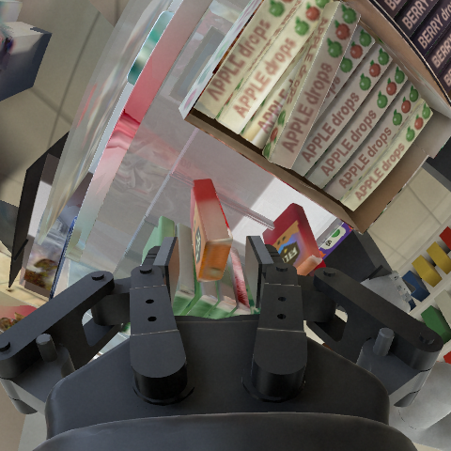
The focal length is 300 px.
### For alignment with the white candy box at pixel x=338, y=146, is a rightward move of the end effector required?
yep

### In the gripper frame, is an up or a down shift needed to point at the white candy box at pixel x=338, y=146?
up

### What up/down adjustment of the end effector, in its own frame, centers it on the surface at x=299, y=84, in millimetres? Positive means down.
-93

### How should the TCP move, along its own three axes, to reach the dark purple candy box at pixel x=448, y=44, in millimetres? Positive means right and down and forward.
[165, -143, 23]

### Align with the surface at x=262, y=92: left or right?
right

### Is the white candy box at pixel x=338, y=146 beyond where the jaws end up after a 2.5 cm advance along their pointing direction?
yep

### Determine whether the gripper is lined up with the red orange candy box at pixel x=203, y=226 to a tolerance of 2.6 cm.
yep

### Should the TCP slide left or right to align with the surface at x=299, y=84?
right

